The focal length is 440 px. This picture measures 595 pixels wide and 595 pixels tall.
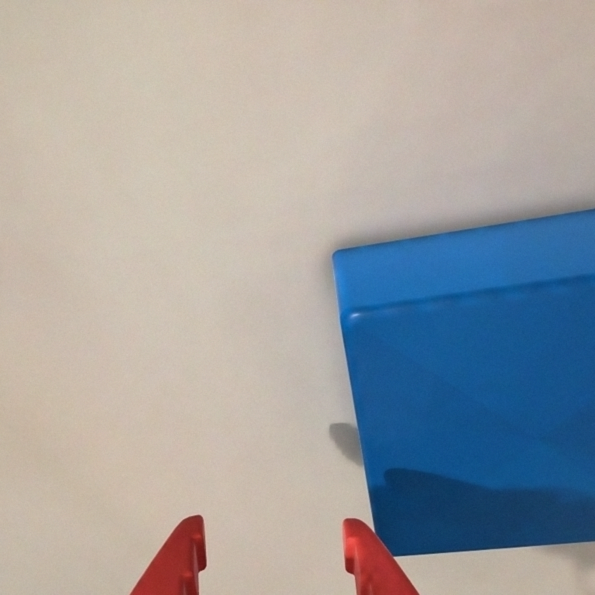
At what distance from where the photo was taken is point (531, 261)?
0.398 feet

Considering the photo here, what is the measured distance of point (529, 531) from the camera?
0.152m

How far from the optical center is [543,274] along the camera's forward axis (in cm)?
11.4

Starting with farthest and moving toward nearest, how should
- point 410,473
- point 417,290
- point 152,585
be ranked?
point 410,473 > point 417,290 > point 152,585

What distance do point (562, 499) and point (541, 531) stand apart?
0.016 m

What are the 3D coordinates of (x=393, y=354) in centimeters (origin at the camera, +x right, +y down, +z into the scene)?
(2.6, 1.6, 12.1)

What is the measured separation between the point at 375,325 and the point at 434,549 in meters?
0.098

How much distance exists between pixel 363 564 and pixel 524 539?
0.310 ft

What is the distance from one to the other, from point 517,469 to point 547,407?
26 millimetres

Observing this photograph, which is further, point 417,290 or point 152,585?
point 417,290

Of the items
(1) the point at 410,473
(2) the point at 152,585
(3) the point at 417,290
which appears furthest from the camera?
(1) the point at 410,473

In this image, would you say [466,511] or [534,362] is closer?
[534,362]

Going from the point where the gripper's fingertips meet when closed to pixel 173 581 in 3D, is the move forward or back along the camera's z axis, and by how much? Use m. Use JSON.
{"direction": "back", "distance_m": 0.022}

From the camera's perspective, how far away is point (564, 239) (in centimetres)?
13.0

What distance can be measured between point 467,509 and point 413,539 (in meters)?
0.023

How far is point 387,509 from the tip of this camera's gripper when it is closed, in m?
0.055

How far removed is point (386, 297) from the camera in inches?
4.68

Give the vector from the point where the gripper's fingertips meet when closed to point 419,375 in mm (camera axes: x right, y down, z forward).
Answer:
(39, -35, 14)

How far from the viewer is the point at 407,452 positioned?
13.7 centimetres

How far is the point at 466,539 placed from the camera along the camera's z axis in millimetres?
155

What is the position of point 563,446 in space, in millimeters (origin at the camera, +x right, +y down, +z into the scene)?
(81, 45, 133)

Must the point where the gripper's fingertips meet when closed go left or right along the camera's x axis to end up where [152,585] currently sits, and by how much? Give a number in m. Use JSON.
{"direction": "left", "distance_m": 0.024}

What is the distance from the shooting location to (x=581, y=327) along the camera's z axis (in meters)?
0.115

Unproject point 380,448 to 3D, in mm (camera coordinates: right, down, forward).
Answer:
(26, 47, 137)

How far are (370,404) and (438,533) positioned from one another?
0.209 feet

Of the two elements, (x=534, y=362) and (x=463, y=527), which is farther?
(x=463, y=527)

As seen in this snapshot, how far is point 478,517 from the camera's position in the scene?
15.0 centimetres
